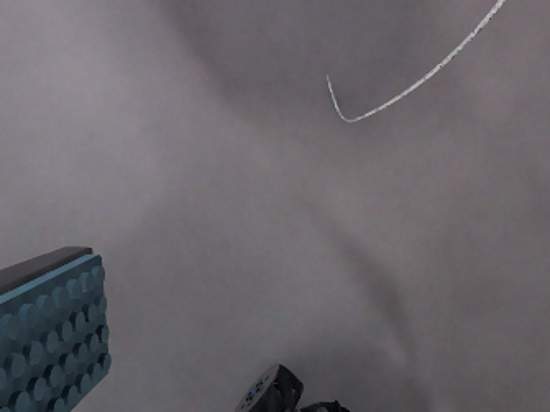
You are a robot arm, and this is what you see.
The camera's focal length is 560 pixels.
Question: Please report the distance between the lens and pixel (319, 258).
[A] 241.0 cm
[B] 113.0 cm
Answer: B

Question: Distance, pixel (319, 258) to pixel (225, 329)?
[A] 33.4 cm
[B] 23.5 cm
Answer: B

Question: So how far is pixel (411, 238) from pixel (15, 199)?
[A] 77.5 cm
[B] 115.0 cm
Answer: A

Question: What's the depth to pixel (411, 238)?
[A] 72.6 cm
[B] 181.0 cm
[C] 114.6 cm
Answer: C

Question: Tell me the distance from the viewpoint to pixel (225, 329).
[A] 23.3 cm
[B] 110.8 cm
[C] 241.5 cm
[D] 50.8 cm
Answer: B

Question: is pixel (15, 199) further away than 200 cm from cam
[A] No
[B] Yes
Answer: A

